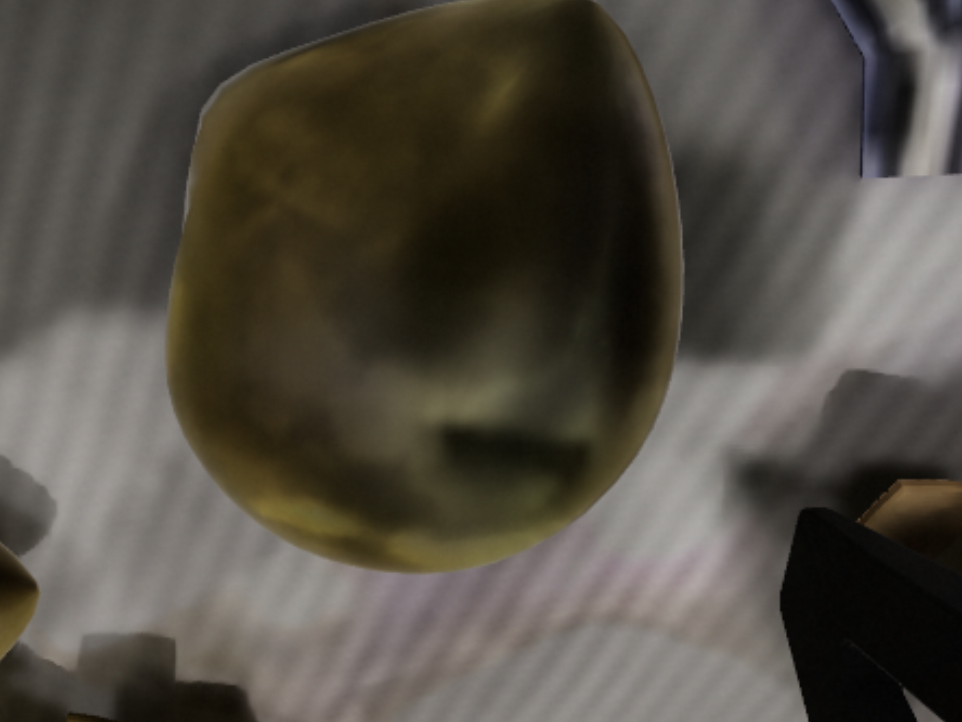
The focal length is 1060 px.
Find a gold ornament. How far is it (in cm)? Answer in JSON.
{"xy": [486, 189], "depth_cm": 12.1}
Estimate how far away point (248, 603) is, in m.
0.189
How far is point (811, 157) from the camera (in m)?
0.148
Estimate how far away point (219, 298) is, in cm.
13.4
